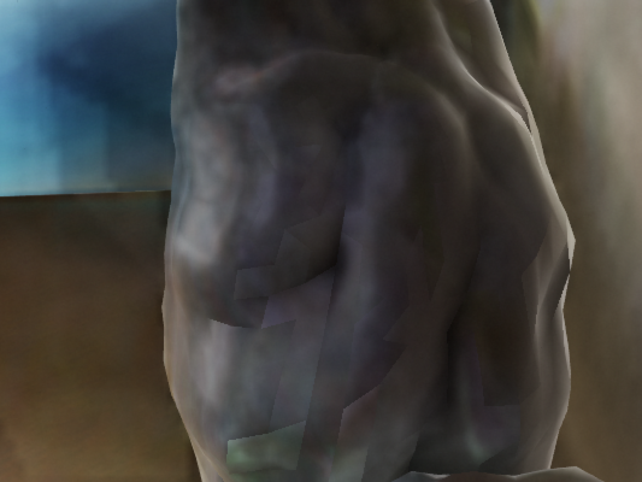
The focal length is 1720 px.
Which of the two, point (x=305, y=86) or point (x=115, y=328), is further from the camera?
Answer:
Point (x=115, y=328)
Which of the two, point (x=460, y=99) or point (x=436, y=476), is further from the camera?
Answer:
Point (x=460, y=99)
Which of the two, point (x=62, y=372) or point (x=240, y=111), is further from the camera?
Answer:
Point (x=62, y=372)
